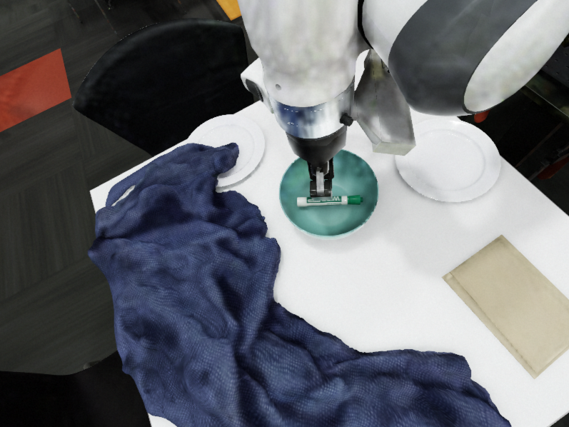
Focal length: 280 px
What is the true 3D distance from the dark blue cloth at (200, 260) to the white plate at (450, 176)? approximately 18.9 inches
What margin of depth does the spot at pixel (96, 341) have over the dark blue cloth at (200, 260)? approximately 31.0 inches
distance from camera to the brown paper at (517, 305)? approximately 16.1 inches
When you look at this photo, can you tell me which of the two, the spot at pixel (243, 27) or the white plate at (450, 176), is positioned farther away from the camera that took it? the spot at pixel (243, 27)
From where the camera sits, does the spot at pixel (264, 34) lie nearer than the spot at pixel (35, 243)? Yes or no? yes
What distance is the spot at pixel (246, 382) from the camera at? approximately 14.2 inches
